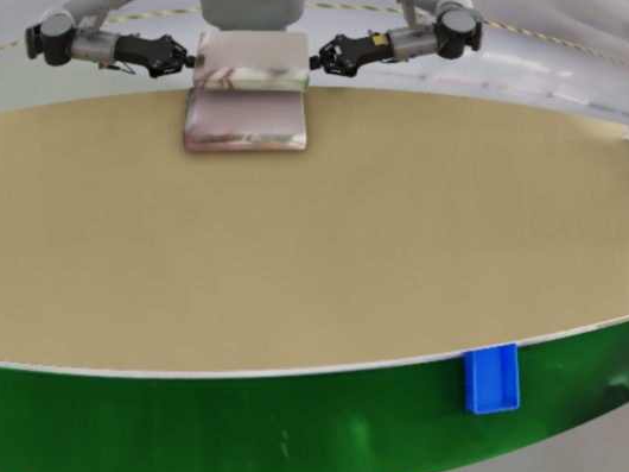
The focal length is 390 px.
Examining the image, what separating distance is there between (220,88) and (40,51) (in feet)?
1.103

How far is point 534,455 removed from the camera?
4.969 ft

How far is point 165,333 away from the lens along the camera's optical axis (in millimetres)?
495

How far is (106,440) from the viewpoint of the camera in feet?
2.475

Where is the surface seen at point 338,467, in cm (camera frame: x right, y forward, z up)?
(5.6, 79.9, -54.0)

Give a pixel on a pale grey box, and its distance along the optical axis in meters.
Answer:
(269,60), 0.593 meters

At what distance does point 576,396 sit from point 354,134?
996mm

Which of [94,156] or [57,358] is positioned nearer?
[57,358]

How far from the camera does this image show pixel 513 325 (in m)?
0.552

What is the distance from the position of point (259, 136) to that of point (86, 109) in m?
0.351

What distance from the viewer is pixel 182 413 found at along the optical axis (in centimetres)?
80.8

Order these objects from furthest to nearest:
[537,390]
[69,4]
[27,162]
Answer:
[537,390] → [69,4] → [27,162]

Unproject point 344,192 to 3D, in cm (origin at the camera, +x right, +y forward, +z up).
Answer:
(4.7, 60.5, 6.9)

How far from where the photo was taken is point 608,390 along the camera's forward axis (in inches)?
36.27

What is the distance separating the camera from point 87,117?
61.1 cm

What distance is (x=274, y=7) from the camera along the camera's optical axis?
0.817m

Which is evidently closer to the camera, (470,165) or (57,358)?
(57,358)

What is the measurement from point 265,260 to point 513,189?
0.462 m
